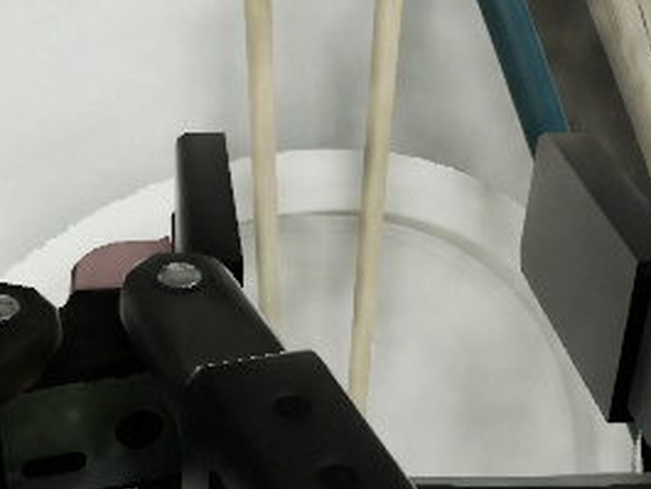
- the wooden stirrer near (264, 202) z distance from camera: 25.7cm
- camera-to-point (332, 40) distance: 28.5cm
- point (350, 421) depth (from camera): 9.9cm
